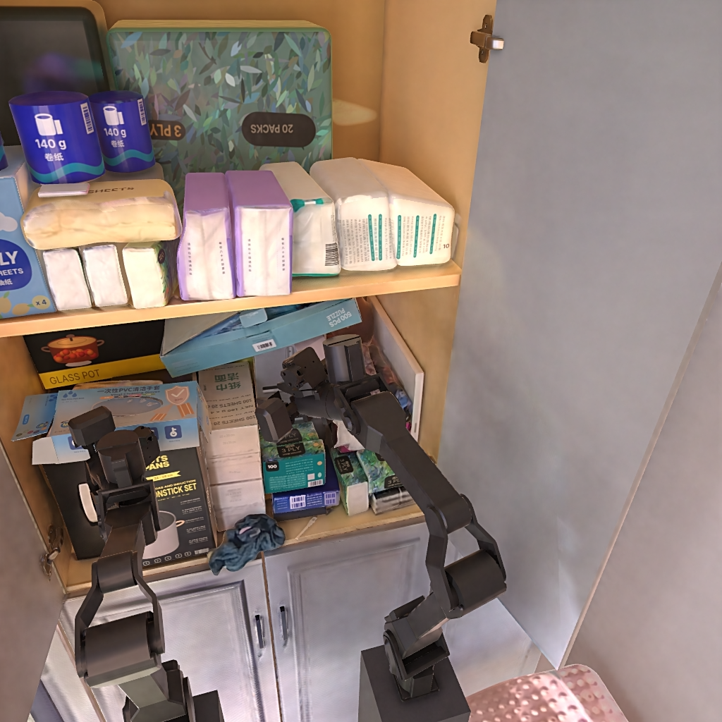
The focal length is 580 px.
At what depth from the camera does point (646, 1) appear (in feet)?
2.01

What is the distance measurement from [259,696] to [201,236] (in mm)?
1311

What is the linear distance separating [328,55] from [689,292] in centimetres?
77.4

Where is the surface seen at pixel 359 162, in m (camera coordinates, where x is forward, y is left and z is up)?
(1.118, 0.003, 0.383)

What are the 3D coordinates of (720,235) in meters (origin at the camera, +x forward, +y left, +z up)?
(0.608, -0.378, 0.131)

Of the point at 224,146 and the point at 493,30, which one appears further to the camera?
the point at 224,146

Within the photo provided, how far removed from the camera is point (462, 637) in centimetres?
169.6

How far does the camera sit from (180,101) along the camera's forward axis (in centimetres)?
104.9

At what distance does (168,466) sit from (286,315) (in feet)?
1.19

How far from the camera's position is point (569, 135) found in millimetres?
743

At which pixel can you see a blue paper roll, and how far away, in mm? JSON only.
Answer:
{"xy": [51, 150], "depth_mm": 833}

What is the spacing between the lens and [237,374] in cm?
131.0

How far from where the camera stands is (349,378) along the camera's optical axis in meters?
0.84

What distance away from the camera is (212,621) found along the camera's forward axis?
1.34m

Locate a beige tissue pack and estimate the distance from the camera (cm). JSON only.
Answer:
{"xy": [142, 207], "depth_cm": 83.1}

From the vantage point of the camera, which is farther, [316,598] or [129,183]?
[316,598]

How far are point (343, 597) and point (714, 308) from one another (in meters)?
1.06

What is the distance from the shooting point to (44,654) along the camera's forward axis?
3.523ft

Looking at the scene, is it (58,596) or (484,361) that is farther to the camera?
(58,596)
